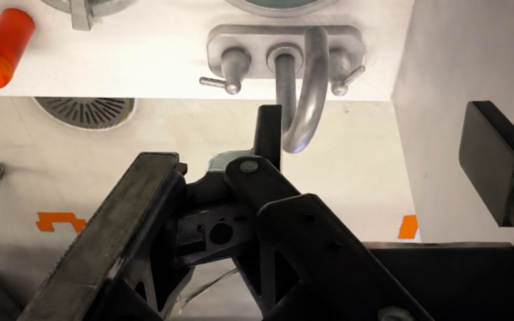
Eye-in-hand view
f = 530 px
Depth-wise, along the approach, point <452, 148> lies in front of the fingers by 199 millimeters.
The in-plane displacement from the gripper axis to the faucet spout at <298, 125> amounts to 12 millimeters left and 100 millimeters down.
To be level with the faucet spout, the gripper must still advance 211 millimeters.
